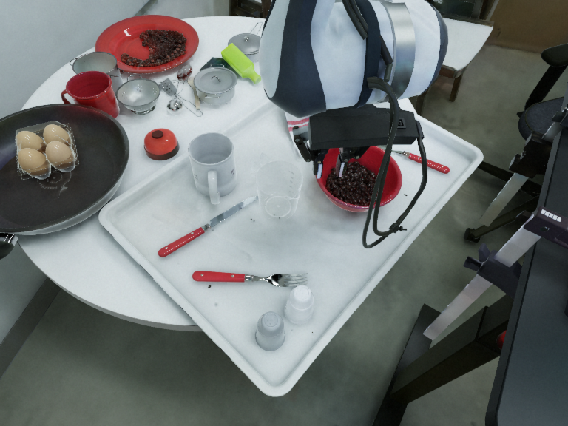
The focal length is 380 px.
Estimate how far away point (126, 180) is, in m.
0.754
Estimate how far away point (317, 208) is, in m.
0.727
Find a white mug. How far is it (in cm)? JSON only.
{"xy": [218, 160], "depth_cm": 75.5}
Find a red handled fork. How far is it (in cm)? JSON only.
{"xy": [274, 282], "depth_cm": 63.4}
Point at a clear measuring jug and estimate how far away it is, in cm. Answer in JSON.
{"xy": [279, 189], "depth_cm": 73.8}
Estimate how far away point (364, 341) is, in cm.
131.5
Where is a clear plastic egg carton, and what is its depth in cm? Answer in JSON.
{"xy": [43, 160], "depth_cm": 69.7}
